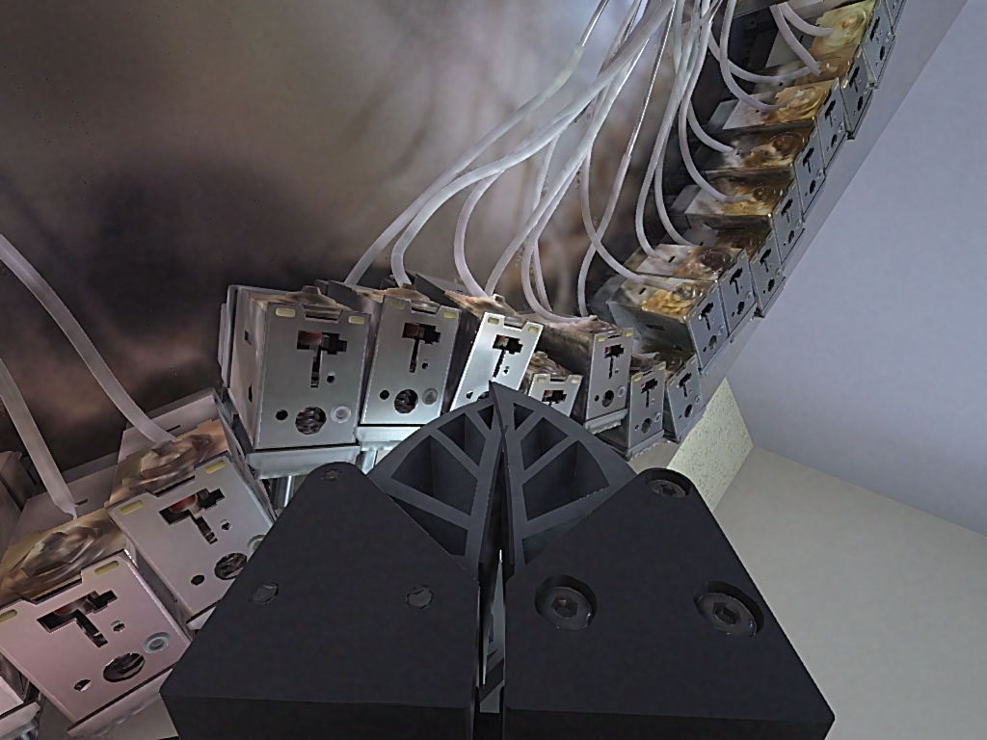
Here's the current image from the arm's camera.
> Is 0.07 m more than the distance from the fingertips to the box-shaped module at <739, 314>? Answer yes or no.
No.
> how far to strafe and how far to raise or lower to aim at pixel <707, 200>
[m] Count left and down as positive.
(-0.10, -0.05)
> Gripper needs to face pixel <109, 187>. What's the shift across and up/down (m)? Use signs: + is left and down.
(+0.11, -0.06)
> From this vantage point, how far off is pixel <109, 187> (m)?
0.12
> How far must the end effector move forward until its tips are level with pixel <626, 433> (m)?
0.05
> in the cam frame, jaws up or down toward pixel <626, 433>
down
> Pixel <707, 200>: still ahead of the fingertips after they advance 0.32 m in the direction they face? Answer yes or no.
No.
